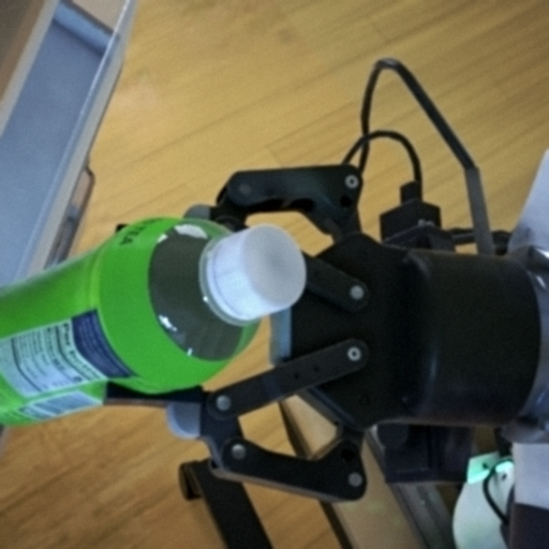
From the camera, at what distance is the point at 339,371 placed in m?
0.373

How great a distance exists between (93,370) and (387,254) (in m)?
0.132

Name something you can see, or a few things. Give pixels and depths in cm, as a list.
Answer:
- green bottle [67,315]: 35.3 cm

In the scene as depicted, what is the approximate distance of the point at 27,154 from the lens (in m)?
0.647

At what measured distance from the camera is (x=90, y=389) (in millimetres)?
370

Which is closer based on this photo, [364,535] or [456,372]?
[456,372]

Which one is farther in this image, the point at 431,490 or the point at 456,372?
the point at 431,490

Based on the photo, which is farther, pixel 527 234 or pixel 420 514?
pixel 420 514

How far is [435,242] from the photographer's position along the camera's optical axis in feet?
1.596

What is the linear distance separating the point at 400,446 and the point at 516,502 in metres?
0.091

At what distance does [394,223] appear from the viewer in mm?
509

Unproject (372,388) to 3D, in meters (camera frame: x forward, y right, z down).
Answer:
(0.381, 0.040, 0.046)

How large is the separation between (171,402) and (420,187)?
21.5 centimetres

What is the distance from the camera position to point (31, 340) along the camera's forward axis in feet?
1.225

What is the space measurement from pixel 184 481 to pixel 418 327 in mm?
1427

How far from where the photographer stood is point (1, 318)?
1.297ft

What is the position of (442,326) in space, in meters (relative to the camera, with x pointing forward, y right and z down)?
(0.368, 0.066, 0.020)

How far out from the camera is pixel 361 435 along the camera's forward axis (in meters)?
0.382
